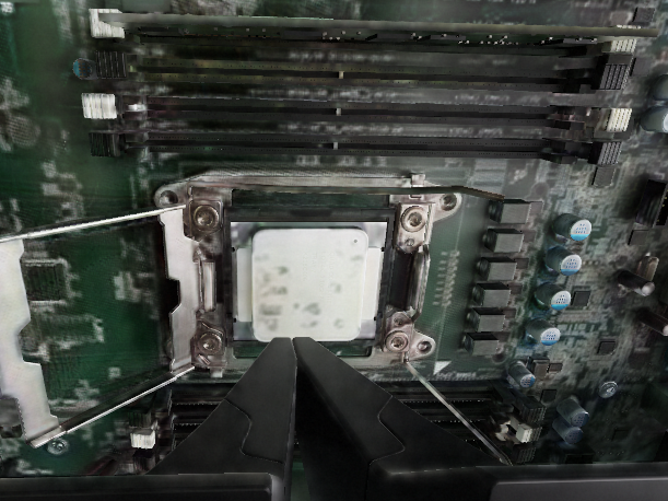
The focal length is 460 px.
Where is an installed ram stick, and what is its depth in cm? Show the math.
Location: (282, 26)
Edge pixels: (104, 22), (645, 37)
Size in pixels = √((645 - 104)² + (37 - 22)²) = 541 px
Physical size ≈ 13.2 cm
Depth = focal length · physical size / size in pixels = 460 · 13.2 / 541 = 11.2 cm
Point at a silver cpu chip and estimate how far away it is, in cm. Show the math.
Location: (309, 279)
Edge pixels: (232, 281), (380, 281)
Size in pixels = 380 - 232 = 148 px
Physical size ≈ 5.2 cm
Depth = focal length · physical size / size in pixels = 460 · 5.2 / 148 = 16.2 cm
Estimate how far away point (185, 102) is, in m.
0.14
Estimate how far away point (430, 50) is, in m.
0.14
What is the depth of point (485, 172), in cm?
15.6
